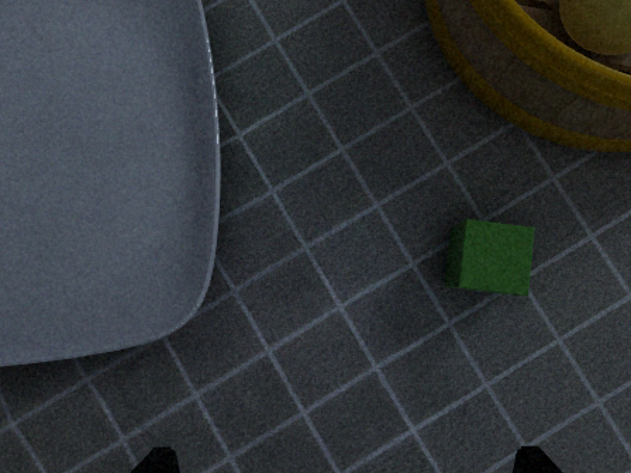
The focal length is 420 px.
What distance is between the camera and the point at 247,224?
0.244m

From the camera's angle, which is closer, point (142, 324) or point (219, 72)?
point (142, 324)

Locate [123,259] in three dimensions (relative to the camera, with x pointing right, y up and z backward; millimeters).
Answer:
(-107, -13, -242)

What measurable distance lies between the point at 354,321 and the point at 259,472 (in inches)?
3.84

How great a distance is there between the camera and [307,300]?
237 millimetres

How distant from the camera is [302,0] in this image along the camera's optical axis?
0.257 metres

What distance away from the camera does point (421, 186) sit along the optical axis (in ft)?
0.774

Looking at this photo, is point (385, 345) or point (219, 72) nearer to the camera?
point (385, 345)

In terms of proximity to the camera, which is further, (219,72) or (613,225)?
(219,72)

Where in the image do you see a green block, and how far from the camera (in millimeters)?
[506,268], 194 millimeters

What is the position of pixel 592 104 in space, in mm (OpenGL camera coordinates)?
(131, 62, -189)

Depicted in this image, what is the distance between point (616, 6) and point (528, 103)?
0.052 m

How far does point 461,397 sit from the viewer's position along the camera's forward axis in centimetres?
22.2

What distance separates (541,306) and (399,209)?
96mm

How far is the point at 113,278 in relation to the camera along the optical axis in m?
0.241

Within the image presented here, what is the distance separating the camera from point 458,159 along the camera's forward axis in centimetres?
23.6

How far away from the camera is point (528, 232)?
7.68 inches

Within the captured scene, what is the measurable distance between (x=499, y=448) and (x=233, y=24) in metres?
0.288
